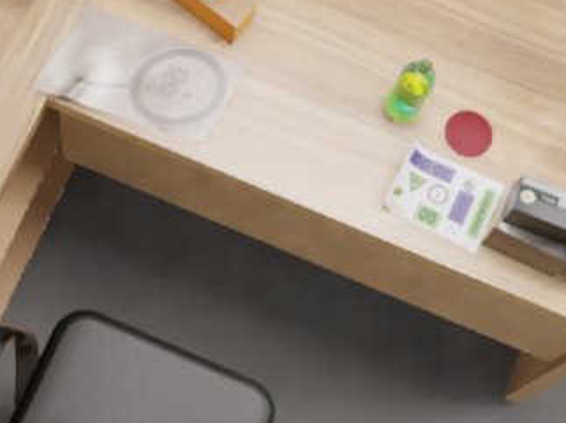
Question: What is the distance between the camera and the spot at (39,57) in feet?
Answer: 7.9 feet

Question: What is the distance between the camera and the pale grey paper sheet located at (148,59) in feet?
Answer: 7.9 feet

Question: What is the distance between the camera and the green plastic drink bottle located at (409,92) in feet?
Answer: 7.6 feet

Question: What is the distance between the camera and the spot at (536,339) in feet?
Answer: 8.9 feet

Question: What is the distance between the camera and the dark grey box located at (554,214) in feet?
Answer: 7.4 feet

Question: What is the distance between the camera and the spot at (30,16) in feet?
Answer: 7.9 feet

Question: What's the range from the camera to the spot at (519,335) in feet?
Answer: 8.9 feet

